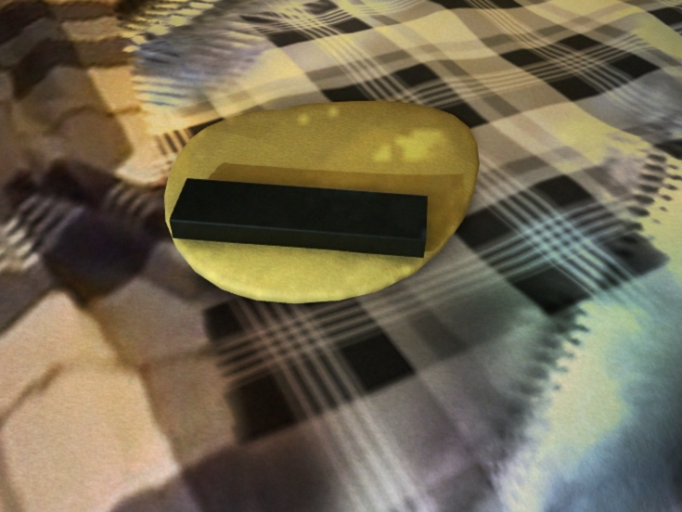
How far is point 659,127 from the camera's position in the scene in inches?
23.29

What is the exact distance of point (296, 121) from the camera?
0.568 m

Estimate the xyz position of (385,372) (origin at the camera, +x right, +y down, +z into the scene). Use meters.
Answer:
(0.025, 0.066, 0.386)

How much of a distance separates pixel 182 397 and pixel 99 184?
0.226 meters

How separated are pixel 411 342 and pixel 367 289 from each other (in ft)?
0.172

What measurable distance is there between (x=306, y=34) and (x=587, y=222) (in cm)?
37.1

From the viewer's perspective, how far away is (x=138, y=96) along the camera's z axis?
619 millimetres

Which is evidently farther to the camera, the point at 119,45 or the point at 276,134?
the point at 119,45

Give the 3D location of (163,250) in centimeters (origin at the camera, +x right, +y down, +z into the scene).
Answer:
(-12.3, -0.4, 47.5)

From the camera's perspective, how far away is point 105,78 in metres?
0.634

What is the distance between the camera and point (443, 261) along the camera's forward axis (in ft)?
1.531

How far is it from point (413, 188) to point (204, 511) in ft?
0.904

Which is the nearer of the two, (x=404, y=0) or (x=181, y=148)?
(x=181, y=148)

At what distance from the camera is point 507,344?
1.319 feet

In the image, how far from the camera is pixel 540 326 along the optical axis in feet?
1.352

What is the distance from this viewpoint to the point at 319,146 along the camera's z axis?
0.540 meters

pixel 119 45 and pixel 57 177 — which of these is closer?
pixel 57 177
